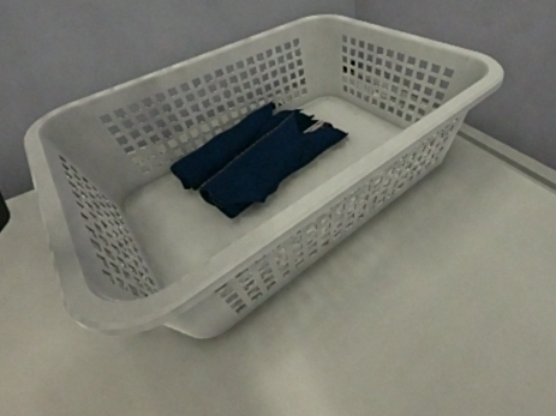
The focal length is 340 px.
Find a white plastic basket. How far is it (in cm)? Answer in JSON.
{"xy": [315, 204], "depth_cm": 19.4}
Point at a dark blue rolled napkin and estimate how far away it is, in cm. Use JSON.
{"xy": [268, 152], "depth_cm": 35.5}
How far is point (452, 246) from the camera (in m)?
0.284
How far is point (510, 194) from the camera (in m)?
0.320
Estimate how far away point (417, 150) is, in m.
0.283
